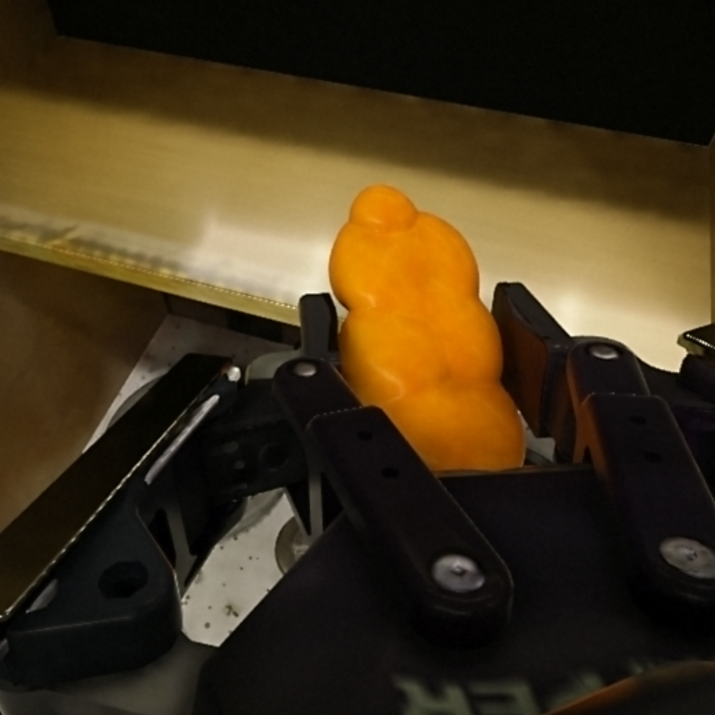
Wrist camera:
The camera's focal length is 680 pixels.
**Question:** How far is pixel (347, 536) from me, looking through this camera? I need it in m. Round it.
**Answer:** Roughly 0.09 meters.

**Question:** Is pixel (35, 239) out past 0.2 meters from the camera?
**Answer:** Yes.

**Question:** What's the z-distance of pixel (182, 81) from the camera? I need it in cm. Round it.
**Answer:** Roughly 30 centimeters.

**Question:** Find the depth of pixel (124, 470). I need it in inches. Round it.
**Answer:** Roughly 4 inches.

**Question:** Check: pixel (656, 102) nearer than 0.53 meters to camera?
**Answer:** Yes.

